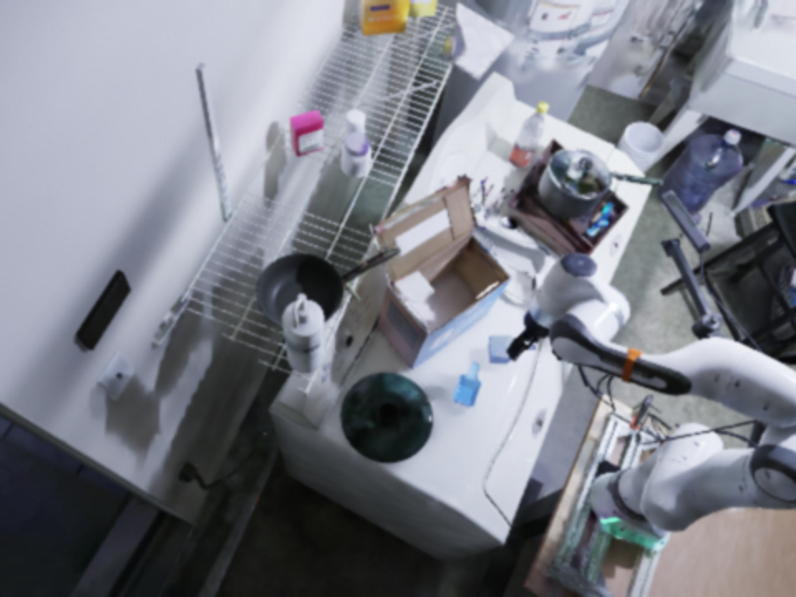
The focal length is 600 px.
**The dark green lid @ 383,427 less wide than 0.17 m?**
no

